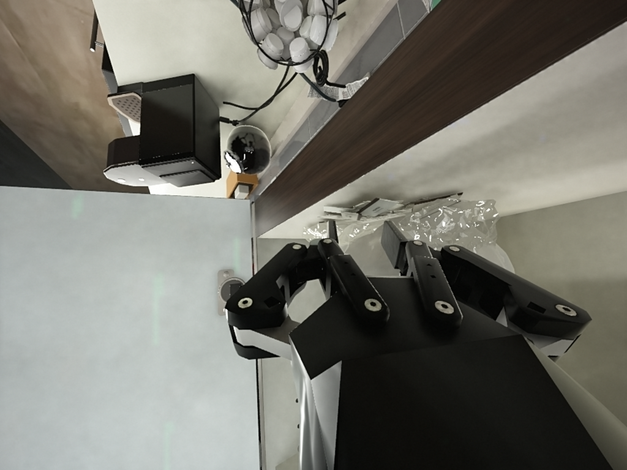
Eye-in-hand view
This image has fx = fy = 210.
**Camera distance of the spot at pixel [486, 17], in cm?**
7.9 cm

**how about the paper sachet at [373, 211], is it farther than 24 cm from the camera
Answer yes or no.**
no

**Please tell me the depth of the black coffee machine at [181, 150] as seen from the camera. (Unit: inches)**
26.2 in

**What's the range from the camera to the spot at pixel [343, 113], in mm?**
148 mm

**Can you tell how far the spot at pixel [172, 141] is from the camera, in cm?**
67.5 cm

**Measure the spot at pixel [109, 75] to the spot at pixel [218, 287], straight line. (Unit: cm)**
101.0 cm

